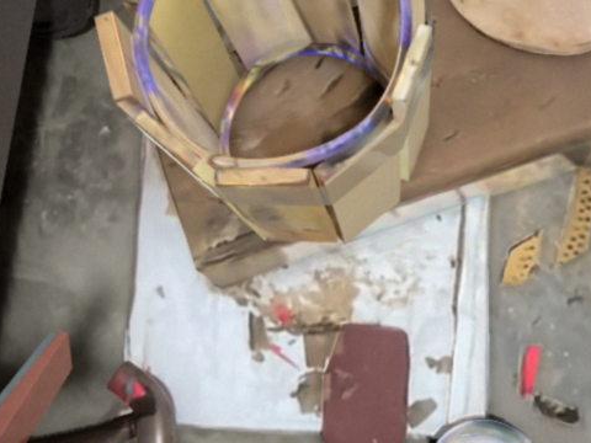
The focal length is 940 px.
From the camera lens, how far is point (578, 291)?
764 mm

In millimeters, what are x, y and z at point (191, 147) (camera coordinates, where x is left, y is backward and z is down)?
(57, -515, -41)

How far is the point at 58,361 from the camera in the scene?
37.1cm

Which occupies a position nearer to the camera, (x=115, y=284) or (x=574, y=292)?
(x=574, y=292)

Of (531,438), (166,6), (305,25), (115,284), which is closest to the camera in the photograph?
(166,6)

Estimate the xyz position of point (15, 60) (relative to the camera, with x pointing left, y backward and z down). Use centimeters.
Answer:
(19.0, -63.2, -10.9)

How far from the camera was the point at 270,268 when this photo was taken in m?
0.794

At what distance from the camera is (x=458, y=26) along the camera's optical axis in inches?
28.76

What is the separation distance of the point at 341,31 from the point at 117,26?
0.220 meters

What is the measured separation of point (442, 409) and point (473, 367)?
1.65 inches

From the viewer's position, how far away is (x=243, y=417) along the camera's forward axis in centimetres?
77.6

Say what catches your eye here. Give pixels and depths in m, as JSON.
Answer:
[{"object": "yellow patterned scrap", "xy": [581, 230], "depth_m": 0.770}, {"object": "yellow offcut", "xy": [523, 249], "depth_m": 0.773}]

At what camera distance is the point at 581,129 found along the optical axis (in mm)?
701

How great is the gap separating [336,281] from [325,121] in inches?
5.55

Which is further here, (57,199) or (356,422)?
(57,199)

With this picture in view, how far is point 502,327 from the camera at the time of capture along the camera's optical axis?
30.17 inches

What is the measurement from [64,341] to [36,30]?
21.14 inches

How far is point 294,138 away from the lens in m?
0.731
